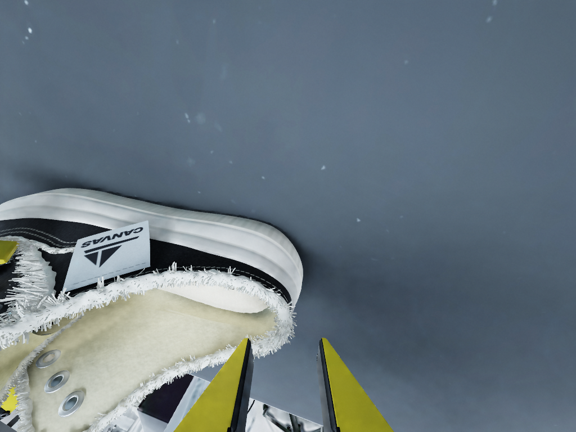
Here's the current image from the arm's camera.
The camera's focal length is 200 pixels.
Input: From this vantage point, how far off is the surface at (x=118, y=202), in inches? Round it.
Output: around 6 inches
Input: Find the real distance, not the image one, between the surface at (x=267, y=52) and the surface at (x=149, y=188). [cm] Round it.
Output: around 12 centimetres
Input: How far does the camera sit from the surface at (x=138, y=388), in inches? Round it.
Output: around 4 inches
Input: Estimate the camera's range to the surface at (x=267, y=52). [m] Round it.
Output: around 0.10 metres
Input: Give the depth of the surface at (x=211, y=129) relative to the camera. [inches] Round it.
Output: around 5 inches
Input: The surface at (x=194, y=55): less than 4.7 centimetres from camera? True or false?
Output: false
